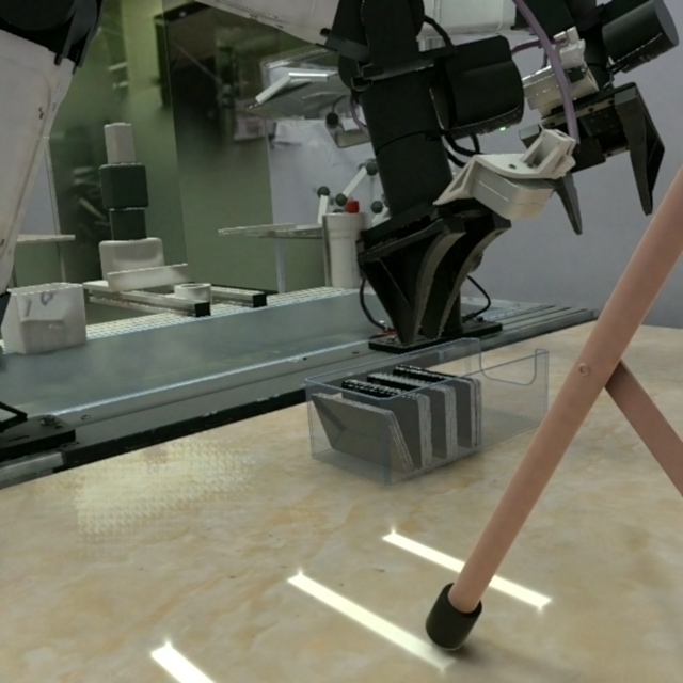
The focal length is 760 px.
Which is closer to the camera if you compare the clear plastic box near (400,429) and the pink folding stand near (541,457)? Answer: the pink folding stand
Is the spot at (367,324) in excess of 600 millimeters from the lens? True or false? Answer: true
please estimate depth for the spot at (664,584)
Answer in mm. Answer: about 393 millimeters
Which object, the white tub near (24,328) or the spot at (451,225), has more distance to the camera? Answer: the white tub near (24,328)
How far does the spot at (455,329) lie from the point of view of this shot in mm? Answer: about 984 millimeters
